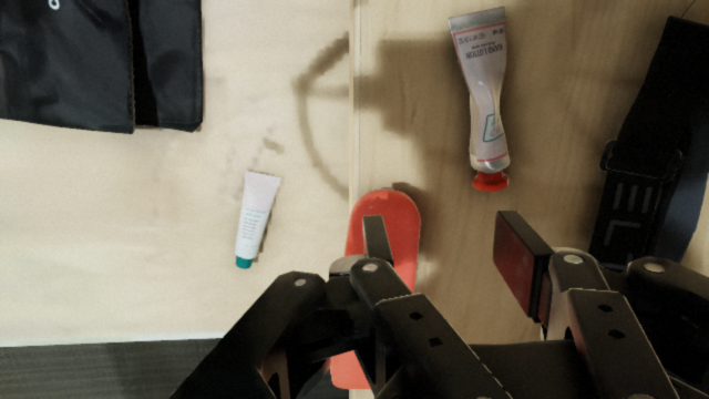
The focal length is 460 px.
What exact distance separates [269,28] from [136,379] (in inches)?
49.42

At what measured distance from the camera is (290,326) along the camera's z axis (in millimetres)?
104

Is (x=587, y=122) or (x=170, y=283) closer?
(x=587, y=122)

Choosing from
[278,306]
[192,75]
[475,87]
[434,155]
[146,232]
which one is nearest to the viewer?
[278,306]

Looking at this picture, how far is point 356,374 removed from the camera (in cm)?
26.2

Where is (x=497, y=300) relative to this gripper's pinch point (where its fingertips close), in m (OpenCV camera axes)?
(0.055, 0.047, 0.103)

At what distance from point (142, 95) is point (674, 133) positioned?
0.28 m

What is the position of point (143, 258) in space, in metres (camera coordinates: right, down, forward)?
(-0.147, 0.041, 0.321)

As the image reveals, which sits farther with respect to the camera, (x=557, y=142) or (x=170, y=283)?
(x=170, y=283)

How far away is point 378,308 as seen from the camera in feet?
0.33

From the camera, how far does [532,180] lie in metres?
0.24

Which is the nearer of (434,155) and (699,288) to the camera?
(699,288)

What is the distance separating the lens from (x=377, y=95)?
21.7 centimetres

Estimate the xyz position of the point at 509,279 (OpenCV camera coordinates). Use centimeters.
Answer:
(5.2, 2.7, 15.6)

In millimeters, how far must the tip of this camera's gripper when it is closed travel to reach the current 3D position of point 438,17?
101

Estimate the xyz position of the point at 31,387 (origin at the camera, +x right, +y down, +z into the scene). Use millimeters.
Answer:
(-855, 497, 1217)

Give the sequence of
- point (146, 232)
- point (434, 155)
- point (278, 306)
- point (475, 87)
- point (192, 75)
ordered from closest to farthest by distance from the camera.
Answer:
point (278, 306) → point (475, 87) → point (434, 155) → point (192, 75) → point (146, 232)

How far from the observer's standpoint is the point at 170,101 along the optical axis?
275 mm

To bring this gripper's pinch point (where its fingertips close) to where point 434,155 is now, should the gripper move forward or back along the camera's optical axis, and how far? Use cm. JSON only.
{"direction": "forward", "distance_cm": 6.1}

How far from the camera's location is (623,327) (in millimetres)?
89

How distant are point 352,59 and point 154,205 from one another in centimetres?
17.6

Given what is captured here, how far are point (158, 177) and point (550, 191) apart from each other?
0.24 m

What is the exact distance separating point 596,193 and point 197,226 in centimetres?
24.9

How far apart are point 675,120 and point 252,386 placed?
21.3 cm

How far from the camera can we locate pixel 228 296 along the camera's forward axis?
34.2 cm

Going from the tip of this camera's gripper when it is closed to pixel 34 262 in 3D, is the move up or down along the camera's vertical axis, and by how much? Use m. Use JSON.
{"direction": "down", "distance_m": 0.029}

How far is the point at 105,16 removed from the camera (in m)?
0.24
